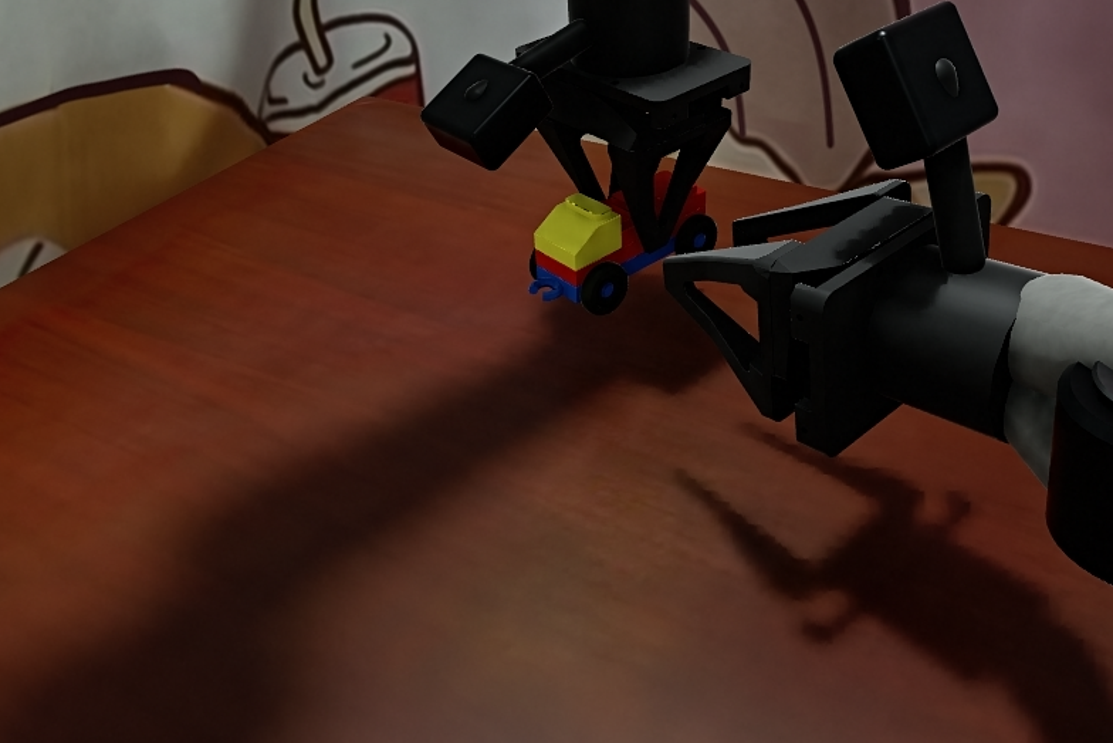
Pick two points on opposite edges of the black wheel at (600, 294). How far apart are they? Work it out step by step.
True span ~ 2.8 cm
Endpoints: (591, 313), (617, 263)
Span in pixels = sqrt((617 - 591)**2 + (313 - 263)**2) = 56 px
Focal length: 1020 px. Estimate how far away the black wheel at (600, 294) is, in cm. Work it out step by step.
Depth = focal length * true span / span in pixels = 1020 * 2.8 / 56 = 51.0 cm
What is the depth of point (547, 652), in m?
0.40
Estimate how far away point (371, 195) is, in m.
0.74
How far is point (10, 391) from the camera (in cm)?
56.2
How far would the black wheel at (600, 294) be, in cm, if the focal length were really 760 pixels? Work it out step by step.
Depth = focal length * true span / span in pixels = 760 * 2.8 / 56 = 38.0 cm
